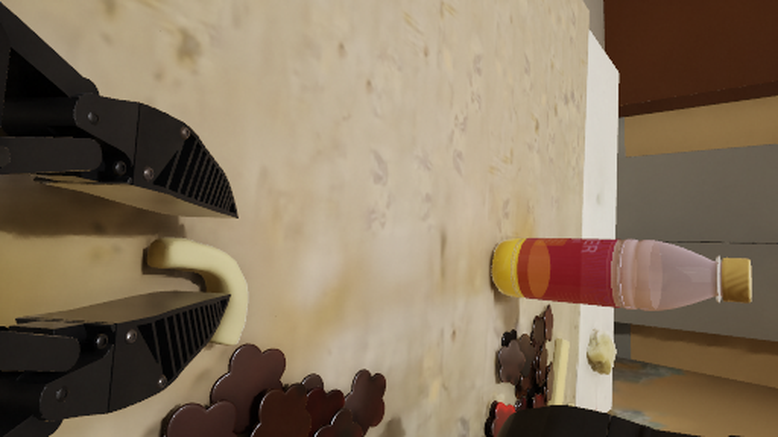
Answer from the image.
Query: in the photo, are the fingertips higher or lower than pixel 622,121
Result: Lower.
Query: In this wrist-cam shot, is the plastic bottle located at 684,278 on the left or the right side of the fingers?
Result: right
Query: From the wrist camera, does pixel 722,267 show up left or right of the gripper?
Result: right
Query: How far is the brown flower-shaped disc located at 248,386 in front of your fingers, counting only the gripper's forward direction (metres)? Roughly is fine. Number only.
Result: 0.04
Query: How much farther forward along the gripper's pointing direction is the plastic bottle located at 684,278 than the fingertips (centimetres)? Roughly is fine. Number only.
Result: 18
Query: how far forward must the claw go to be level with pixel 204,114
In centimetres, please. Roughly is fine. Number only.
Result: 2
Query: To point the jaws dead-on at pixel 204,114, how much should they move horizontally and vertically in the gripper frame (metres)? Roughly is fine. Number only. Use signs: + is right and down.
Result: (-0.01, -0.06)
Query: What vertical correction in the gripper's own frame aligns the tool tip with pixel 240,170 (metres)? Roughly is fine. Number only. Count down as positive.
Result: -0.04
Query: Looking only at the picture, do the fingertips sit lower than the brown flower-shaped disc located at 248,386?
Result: Nope.
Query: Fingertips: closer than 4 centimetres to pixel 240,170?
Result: Nope.
